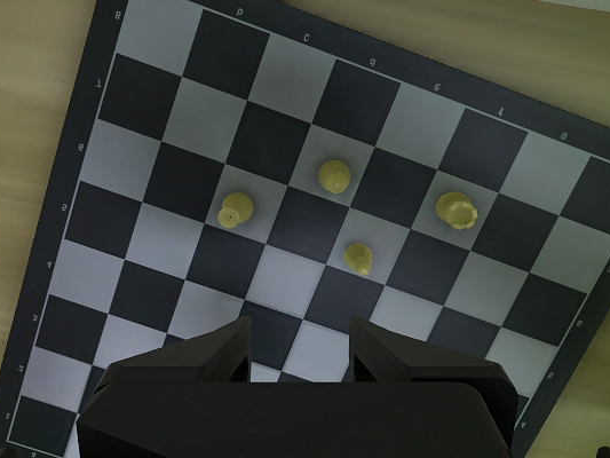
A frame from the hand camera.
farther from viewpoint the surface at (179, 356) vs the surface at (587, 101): the surface at (587, 101)
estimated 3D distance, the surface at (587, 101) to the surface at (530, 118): 4.4 cm
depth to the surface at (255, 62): 29.2 cm
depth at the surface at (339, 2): 30.3 cm
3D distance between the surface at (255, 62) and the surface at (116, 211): 11.5 cm
